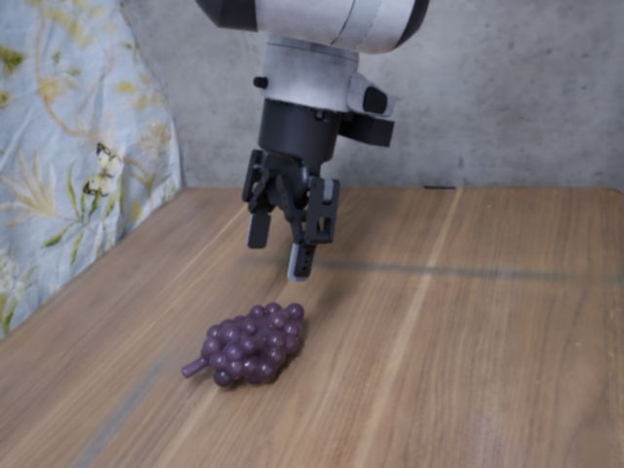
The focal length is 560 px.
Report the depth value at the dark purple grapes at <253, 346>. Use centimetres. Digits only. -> 55.2
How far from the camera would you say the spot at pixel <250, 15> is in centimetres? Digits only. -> 38.7
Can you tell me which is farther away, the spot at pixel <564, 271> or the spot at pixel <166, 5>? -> spot at pixel <166, 5>
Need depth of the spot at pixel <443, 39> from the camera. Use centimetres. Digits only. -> 76.7
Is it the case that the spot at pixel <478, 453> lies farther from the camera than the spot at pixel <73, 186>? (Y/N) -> N
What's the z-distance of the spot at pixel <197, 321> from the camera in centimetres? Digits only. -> 69.2
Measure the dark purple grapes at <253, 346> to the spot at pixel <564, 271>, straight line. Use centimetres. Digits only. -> 36.2
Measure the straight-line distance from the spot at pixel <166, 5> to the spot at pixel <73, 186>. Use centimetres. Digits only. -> 33.2
